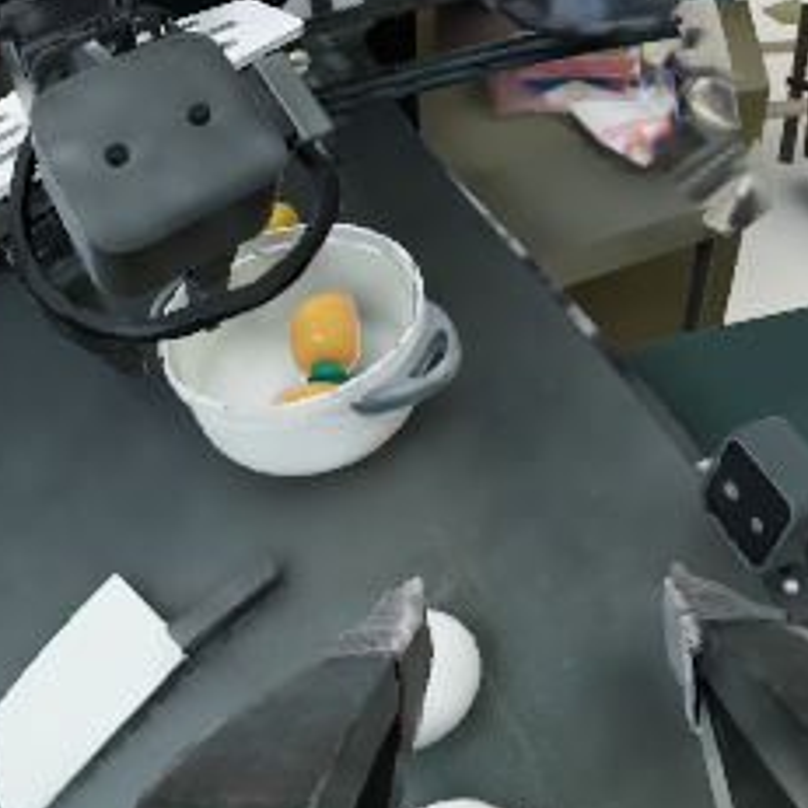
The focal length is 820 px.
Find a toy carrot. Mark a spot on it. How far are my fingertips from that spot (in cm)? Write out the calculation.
Where the fingertips would meet: at (541, 598), depth ≈ 15.2 cm
Toy carrot: at (309, 337), depth ≈ 35.1 cm
Forward = object depth − fingertip depth = 35.1 − 15.2 = 19.9 cm
Right of the fingertips ≈ -9.4 cm
Down from the fingertips ≈ -8.8 cm
Distance = √(forward² + right² + down²) = √(19.9² + (-9.4)² + (-8.8)²) = 23.7 cm
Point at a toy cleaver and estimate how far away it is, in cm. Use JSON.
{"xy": [110, 634], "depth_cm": 29.5}
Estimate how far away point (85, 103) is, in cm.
14.4
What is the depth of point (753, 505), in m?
0.297
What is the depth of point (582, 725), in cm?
28.3
